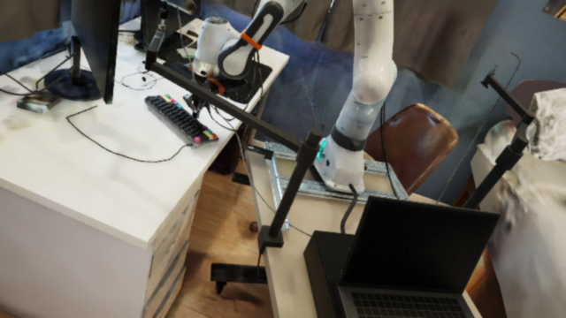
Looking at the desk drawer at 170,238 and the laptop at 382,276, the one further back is the desk drawer.
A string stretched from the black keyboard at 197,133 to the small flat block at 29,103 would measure 1.7 feet.
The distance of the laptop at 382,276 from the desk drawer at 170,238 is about 2.2 feet.
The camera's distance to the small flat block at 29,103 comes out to 4.1 feet.
